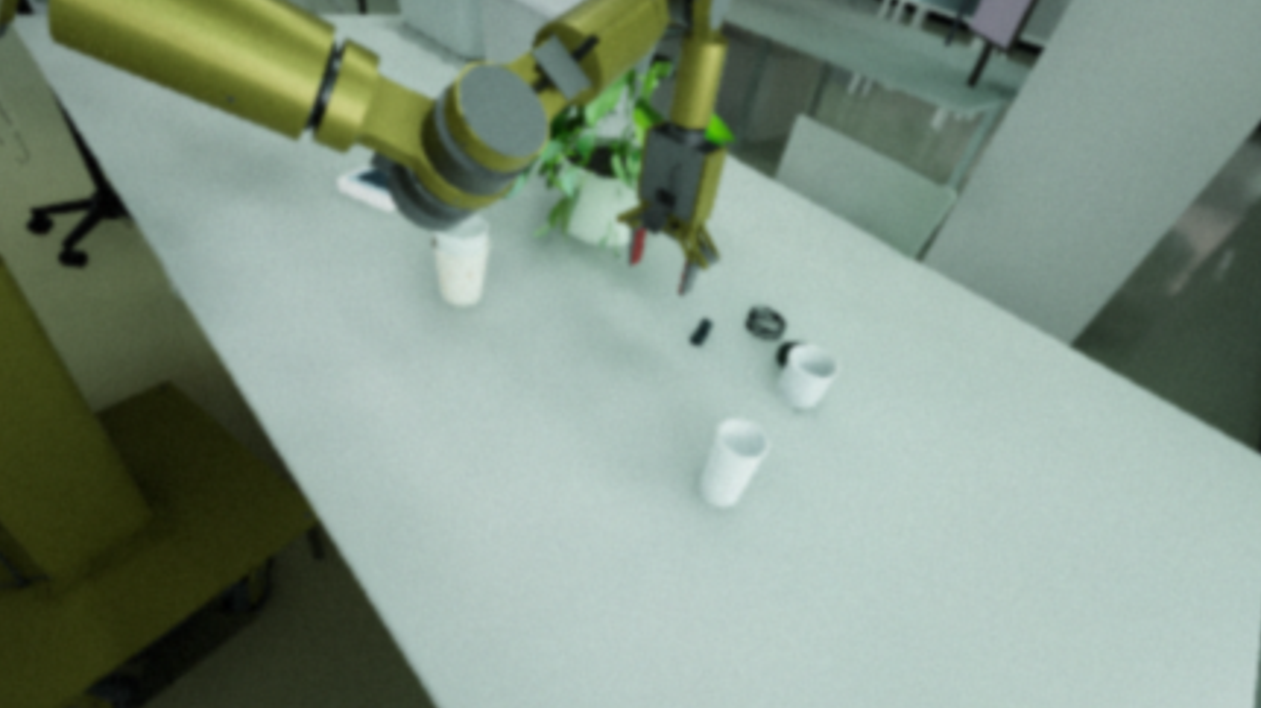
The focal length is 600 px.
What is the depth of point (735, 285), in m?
1.030
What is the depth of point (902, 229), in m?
1.234
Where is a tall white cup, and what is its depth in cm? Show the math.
Location: (729, 472)
Endpoints: (706, 500), (751, 423)
Span in pixels = sqrt((751 - 706)**2 + (500 - 423)**2) = 89 px
True span ~ 10.1 cm
Depth = focal length * true span / span in pixels = 600 * 10.1 / 89 = 68.1 cm
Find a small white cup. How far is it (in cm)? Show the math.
Location: (817, 370)
Endpoints: (792, 403), (820, 348)
Span in pixels = sqrt((820 - 792)**2 + (403 - 348)**2) = 62 px
True span ~ 8.7 cm
Depth = focal length * true span / span in pixels = 600 * 8.7 / 62 = 84.2 cm
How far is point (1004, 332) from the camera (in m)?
1.079
